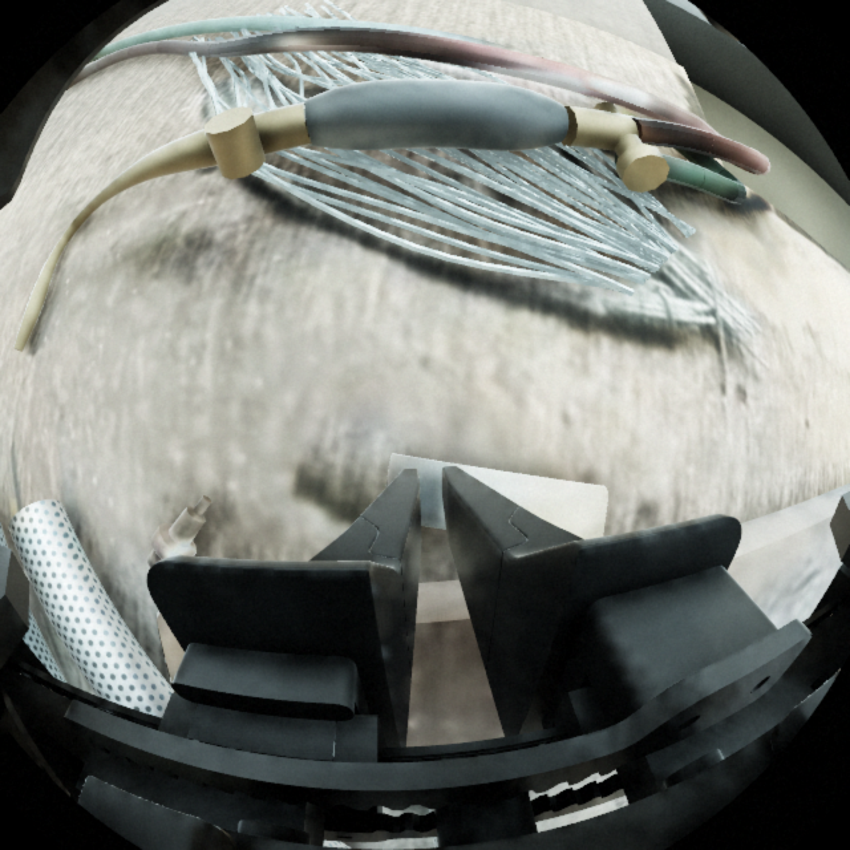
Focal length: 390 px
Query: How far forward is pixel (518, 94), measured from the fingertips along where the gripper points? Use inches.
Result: 2.4
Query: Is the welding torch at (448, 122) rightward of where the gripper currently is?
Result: yep
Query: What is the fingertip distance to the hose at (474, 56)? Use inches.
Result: 7.8
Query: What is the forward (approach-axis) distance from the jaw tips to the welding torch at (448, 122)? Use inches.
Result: 2.4
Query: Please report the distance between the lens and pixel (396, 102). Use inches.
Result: 4.5
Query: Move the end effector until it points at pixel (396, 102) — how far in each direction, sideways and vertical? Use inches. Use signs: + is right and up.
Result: (-0.4, +5.3)
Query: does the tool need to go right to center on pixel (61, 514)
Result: nope
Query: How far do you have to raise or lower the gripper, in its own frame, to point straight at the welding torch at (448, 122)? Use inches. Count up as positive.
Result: +5.0
